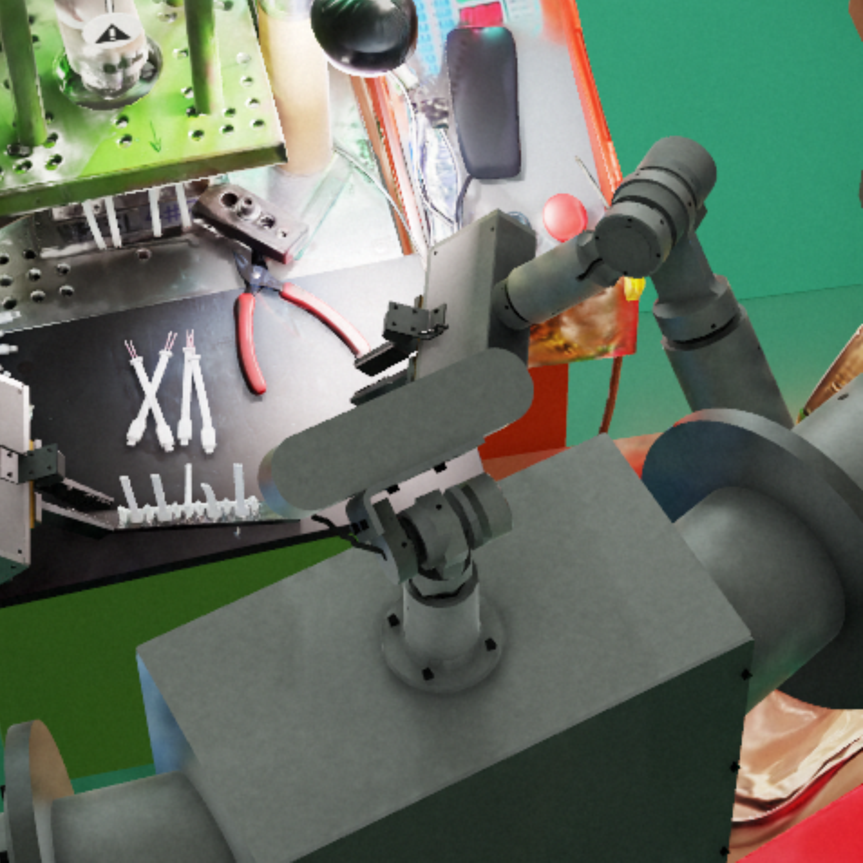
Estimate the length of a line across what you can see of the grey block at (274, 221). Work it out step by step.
Actual size ≈ 11.0 cm
Opposite edges: (200, 225), (325, 219)
Size in pixels = sqrt((325 - 200)^2 + (225 - 219)^2) = 125 px
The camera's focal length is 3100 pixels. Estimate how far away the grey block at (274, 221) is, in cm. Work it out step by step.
Depth = focal length * actual size / size in pixels = 3100 * 11.0 / 125 = 272.8 cm
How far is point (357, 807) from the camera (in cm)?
175.7
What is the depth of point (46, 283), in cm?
270.9
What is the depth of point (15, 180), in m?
2.583
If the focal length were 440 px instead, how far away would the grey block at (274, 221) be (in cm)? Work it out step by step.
Depth = focal length * actual size / size in pixels = 440 * 11.0 / 125 = 38.7 cm
